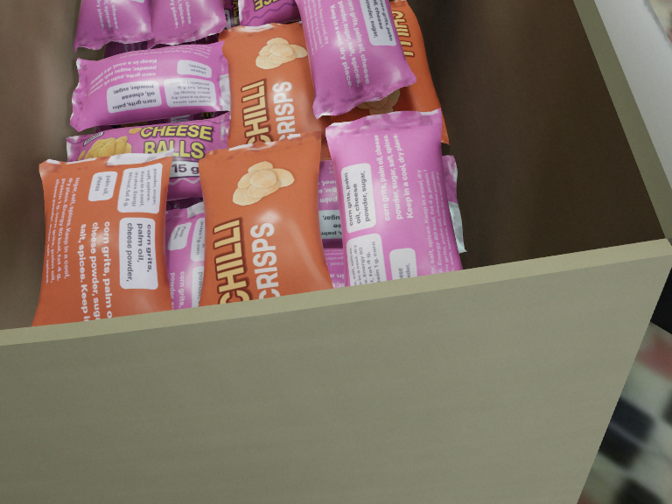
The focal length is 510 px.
Camera distance of the pink packet seen at [372, 208]?
(A) 46 cm (B) 73 cm (C) 29 cm (D) 19 cm
(C)
What distance separates the spot at [402, 164] from the camera?
(A) 30 cm (B) 122 cm (C) 61 cm
(A)
Which is closest to the camera between the spot at [545, 100] and the spot at [351, 282]?
(A) the spot at [351, 282] (B) the spot at [545, 100]
(B)
How far off is the spot at [547, 212] from whoever took this picture?
(A) 13 cm (B) 20 cm (C) 31 cm
(B)
Tell me the distance from the viewpoint to the spot at [85, 465].
(A) 25 cm (B) 17 cm
(B)
What's the distance to the spot at [175, 157] from the camera position?
(A) 71 cm (B) 36 cm
(B)
How far does the camera sit from the spot at [167, 185]?
(A) 145 cm (B) 34 cm (C) 70 cm (D) 17 cm
(B)
I'm wondering how far the spot at [547, 212] is from the pink packet seen at [372, 208].
(A) 5 cm (B) 24 cm (C) 11 cm
(C)
